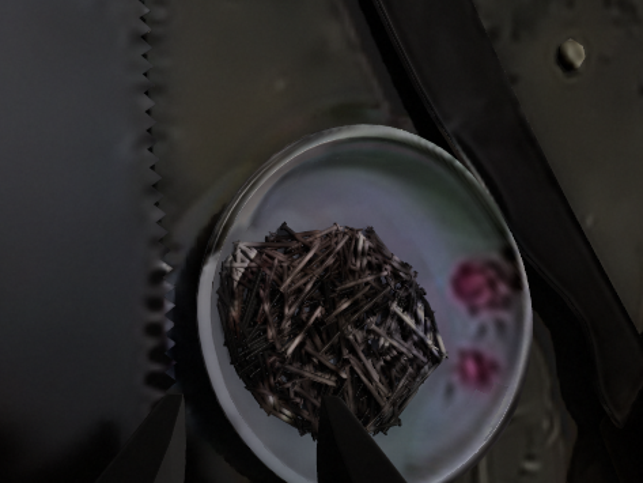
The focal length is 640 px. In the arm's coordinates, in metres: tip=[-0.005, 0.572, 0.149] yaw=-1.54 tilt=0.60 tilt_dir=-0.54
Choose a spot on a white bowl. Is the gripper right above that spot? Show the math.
White bowl: pixel (491, 348)
Going straight down, the gripper lands at: (160, 346)
Offset right in the image ≈ 0.101 m
Offset up in the image ≈ -0.003 m
Image right, in the arm's axes = (cos(yaw), sin(yaw)) = (cos(-1.54), sin(-1.54)) = (0.031, -1.000)
Image up, in the arm's axes = (-sin(yaw), cos(yaw)) = (1.000, 0.031)
Move = offset right × image right + offset up × image up = 0.101 × (0.031, -1.000) + (-0.003) × (1.000, 0.031) = (0.000, -0.101) m
Goal = tip + move = (-0.005, 0.572) + (0.000, -0.101) = (-0.005, 0.471) m
Distance to move = √(0.000² + (-0.101)²) = 0.101 m
Lined up (within 0.02 m)? 0.101 ≥ 0.02, so no
